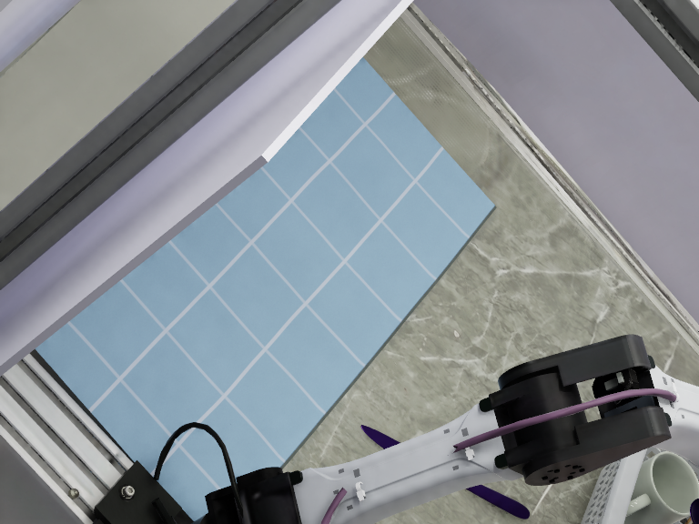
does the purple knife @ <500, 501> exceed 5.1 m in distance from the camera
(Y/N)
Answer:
N
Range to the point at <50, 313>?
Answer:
Estimated at 1.45 m.
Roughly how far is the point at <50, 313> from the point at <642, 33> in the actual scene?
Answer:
About 0.40 m apart.
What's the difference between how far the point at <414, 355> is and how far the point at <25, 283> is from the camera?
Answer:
Around 0.56 m deeper.
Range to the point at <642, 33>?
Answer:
About 1.30 m.
